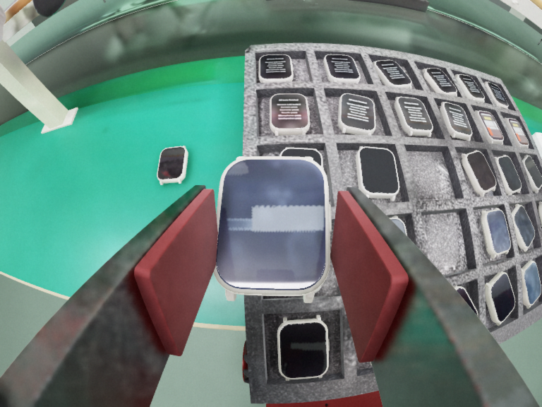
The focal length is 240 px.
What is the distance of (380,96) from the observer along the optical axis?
0.227 meters

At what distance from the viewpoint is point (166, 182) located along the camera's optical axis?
0.282 metres

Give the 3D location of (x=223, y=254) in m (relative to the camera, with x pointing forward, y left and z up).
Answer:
(0.074, 0.015, -0.016)

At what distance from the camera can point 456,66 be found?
0.251 meters

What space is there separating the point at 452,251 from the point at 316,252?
19.6 cm

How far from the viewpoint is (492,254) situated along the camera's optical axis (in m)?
0.173

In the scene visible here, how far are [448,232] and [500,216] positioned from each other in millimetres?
77

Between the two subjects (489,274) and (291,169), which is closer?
(291,169)

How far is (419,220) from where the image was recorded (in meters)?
0.183

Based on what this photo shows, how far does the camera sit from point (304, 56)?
26.3 centimetres

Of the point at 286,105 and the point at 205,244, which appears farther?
the point at 286,105

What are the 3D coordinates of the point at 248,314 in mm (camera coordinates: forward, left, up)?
(167, 17, -82)

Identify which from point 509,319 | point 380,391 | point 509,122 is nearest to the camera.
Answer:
point 380,391

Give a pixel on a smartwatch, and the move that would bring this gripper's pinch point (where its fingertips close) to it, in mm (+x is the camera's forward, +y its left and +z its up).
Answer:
(282,209), offset (3, -2, 5)

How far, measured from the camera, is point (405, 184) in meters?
0.195

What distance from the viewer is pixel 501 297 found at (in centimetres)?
15.3

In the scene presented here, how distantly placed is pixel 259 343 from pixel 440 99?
32.1 cm

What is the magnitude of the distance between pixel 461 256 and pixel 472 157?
4.34 inches
